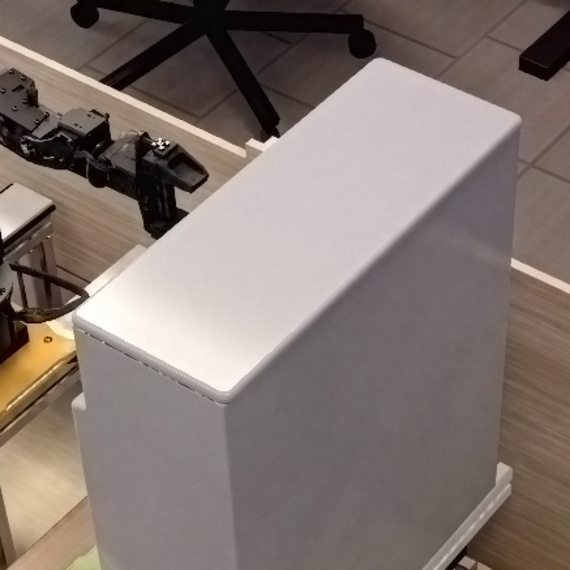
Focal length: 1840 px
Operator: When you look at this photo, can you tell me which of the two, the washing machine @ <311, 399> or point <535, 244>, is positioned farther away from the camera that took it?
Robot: point <535, 244>
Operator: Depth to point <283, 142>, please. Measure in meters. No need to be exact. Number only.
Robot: 1.5
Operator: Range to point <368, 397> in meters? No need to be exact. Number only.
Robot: 1.4
